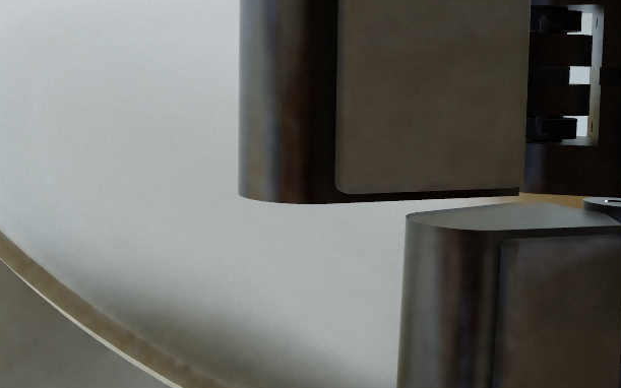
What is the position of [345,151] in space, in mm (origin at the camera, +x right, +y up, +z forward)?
(4, 5, 89)

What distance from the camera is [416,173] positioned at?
0.301 feet

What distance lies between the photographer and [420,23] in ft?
0.293

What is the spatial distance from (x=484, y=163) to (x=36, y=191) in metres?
0.092

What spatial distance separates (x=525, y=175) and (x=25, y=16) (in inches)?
5.42

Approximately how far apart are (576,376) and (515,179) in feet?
0.120

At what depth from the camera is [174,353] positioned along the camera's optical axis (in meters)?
0.134

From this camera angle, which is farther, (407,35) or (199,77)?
(199,77)

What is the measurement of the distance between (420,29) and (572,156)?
0.032 m

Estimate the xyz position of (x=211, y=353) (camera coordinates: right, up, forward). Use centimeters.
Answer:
(-1.7, -2.7, 14.0)

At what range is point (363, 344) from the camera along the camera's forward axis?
165mm

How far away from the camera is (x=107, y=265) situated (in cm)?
14.6

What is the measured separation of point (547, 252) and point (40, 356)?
14.9cm

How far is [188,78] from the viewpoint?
0.221 metres

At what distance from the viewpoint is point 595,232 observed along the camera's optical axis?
0.119 meters

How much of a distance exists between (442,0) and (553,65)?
25 mm

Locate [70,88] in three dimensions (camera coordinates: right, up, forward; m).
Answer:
(-0.056, 0.024, 0.189)

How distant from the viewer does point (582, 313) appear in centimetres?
11.7

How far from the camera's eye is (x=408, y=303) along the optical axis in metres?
0.117
